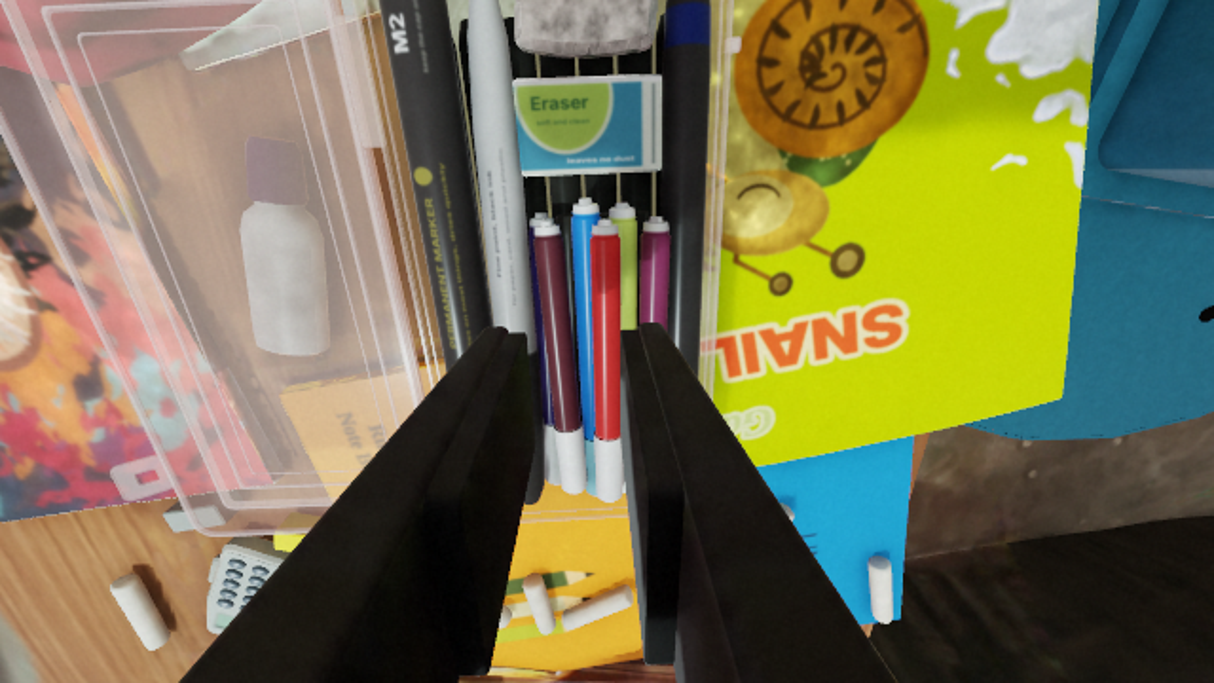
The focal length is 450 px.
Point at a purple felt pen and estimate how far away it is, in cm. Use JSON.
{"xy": [657, 308], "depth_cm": 12.3}
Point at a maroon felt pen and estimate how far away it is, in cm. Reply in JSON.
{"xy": [564, 389], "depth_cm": 13.1}
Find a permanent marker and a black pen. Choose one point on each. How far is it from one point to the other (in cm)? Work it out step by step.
Permanent marker: pixel (433, 126), depth ≈ 10.5 cm
Black pen: pixel (689, 257), depth ≈ 12.1 cm
Offset across the image ≈ 6.9 cm
Depth offset = 12.1 − 10.5 = 1.6 cm
Straight-line distance = √(offset across the image² + depth offset²) = √(6.9² + 1.6²) = 7.1 cm
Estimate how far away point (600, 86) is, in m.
0.108
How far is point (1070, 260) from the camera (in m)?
0.148
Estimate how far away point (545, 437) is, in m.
0.144
